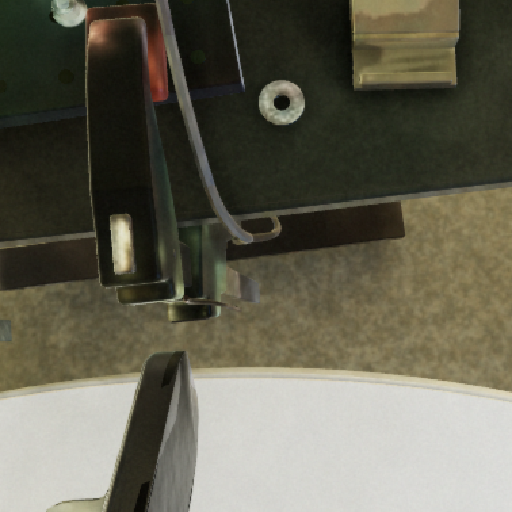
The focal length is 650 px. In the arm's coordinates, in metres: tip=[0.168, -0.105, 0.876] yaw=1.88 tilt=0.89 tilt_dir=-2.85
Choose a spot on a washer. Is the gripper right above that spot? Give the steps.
Washer: at (297, 113)
Where the gripper would land: (343, 321)
Gap right in the image ≈ -0.024 m
Gap up in the image ≈ 0.090 m
Image right, in the arm's axes = (cos(yaw), sin(yaw)) = (cos(1.88), sin(1.88)) = (-0.304, 0.953)
Image up, in the arm's axes = (-sin(yaw), cos(yaw)) = (-0.953, -0.304)
Move = gap right * image right + gap up * image up = -0.024 * (-0.304, 0.953) + 0.090 * (-0.953, -0.304) = (-0.078, -0.050) m
Goal = tip + move = (0.168, -0.105) + (-0.078, -0.050) = (0.090, -0.155) m
Distance to move = sqrt((-0.078)^2 + (-0.050)^2) = 0.093 m
Lined up (within 0.02 m)? 0.093 >= 0.02, so no
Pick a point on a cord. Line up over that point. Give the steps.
Cord: at (178, 80)
Where the gripper would land: (343, 321)
Gap right in the image ≈ -0.064 m
Gap up in the image ≈ 0.089 m
Image right, in the arm's axes = (cos(yaw), sin(yaw)) = (cos(1.88), sin(1.88)) = (-0.304, 0.953)
Image up, in the arm's axes = (-sin(yaw), cos(yaw)) = (-0.953, -0.304)
Move = gap right * image right + gap up * image up = -0.064 * (-0.304, 0.953) + 0.089 * (-0.953, -0.304) = (-0.065, -0.088) m
Goal = tip + move = (0.168, -0.105) + (-0.065, -0.088) = (0.103, -0.193) m
Distance to move = sqrt((-0.065)^2 + (-0.088)^2) = 0.109 m
Lined up before moving (within 0.02 m)? 0.109 >= 0.02, so no
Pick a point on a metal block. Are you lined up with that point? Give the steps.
Metal block: at (397, 33)
Where the gripper would land: (343, 321)
Gap right in the image ≈ 0.017 m
Gap up in the image ≈ 0.118 m
Image right, in the arm's axes = (cos(yaw), sin(yaw)) = (cos(1.88), sin(1.88)) = (-0.304, 0.953)
Image up, in the arm's axes = (-sin(yaw), cos(yaw)) = (-0.953, -0.304)
Move = gap right * image right + gap up * image up = 0.017 * (-0.304, 0.953) + 0.118 * (-0.953, -0.304) = (-0.118, -0.020) m
Goal = tip + move = (0.168, -0.105) + (-0.118, -0.020) = (0.050, -0.125) m
Distance to move = sqrt((-0.118)^2 + (-0.020)^2) = 0.120 m
Lined up (within 0.02 m)? 0.120 >= 0.02, so no
